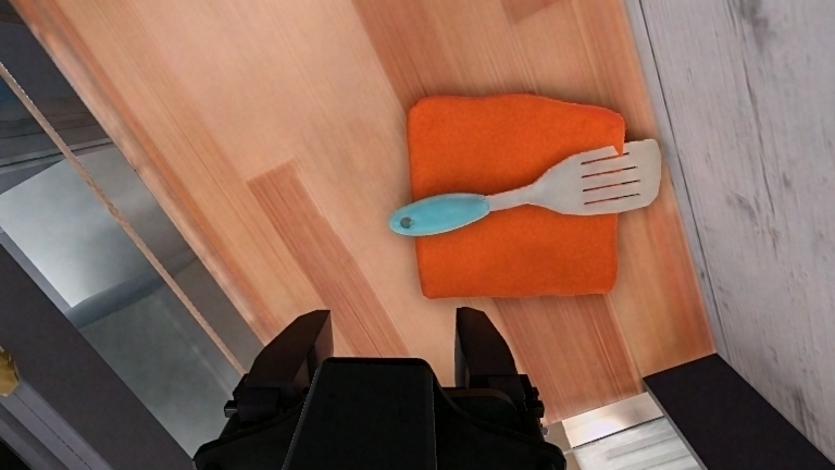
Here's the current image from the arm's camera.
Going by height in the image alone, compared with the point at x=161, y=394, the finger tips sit higher.
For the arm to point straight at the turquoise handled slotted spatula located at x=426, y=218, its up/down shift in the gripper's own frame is 1.4 inches up.
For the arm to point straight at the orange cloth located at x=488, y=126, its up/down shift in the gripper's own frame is 3.1 inches up.
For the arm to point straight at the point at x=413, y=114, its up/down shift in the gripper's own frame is 3.3 inches up.
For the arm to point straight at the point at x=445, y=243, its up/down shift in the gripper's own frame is 0.7 inches up.
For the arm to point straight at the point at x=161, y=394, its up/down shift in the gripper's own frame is 9.0 inches down.
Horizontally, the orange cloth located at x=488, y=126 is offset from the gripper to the right.
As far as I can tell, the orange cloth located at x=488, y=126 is 7.9 inches from the camera.
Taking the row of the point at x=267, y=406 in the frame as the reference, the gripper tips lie above it.
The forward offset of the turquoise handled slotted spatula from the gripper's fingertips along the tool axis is 1.9 inches.
